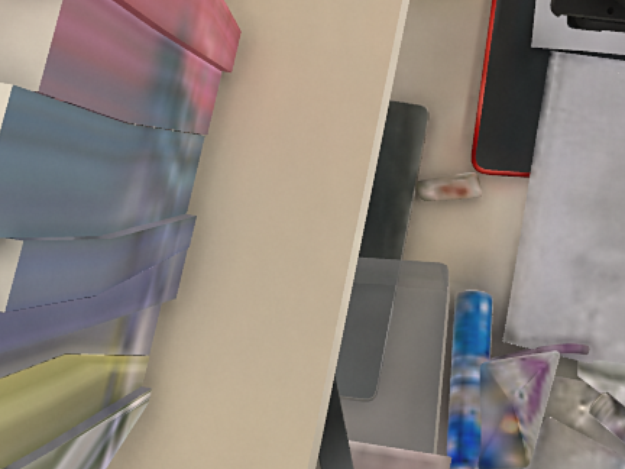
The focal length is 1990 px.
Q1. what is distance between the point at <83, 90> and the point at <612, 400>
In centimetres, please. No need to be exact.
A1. 70 centimeters

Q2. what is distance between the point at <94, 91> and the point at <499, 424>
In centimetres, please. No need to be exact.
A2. 65 centimeters

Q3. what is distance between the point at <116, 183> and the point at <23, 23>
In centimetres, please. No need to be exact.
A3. 11 centimeters

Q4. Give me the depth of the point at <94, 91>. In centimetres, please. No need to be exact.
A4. 58 centimeters

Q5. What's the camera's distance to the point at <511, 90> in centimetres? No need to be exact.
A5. 129 centimeters

